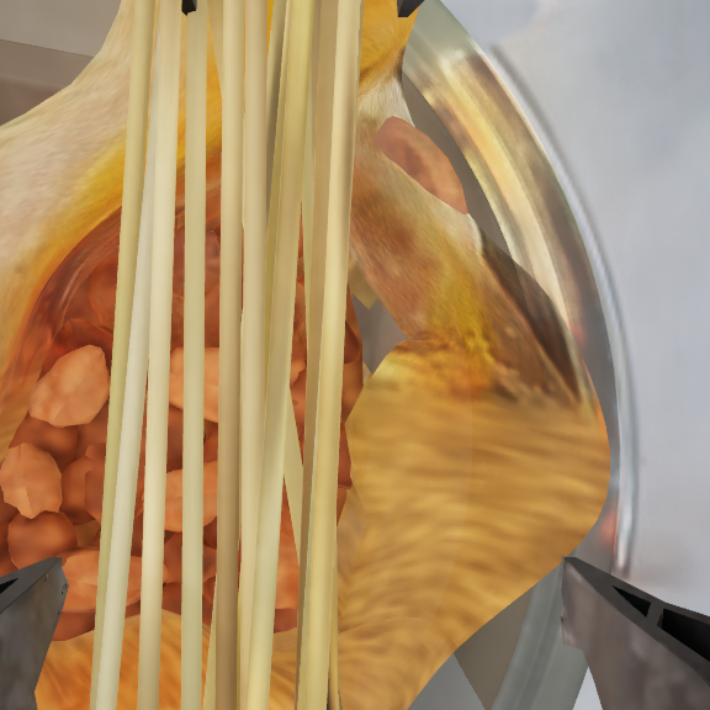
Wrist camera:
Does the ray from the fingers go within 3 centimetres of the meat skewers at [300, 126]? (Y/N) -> N.
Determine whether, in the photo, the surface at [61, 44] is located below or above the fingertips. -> The surface at [61, 44] appears above the fingertips in the photo.
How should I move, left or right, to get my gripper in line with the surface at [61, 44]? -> Left, judging by the image.
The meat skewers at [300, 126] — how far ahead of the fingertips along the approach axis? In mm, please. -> Roughly 20 millimetres ahead of the tips.
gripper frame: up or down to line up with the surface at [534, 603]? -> It's down.
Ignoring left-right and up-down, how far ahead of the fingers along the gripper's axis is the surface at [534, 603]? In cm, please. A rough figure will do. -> 16 centimetres forward.
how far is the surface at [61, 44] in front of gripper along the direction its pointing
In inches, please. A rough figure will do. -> 11 inches or so.
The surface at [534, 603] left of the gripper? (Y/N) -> N.
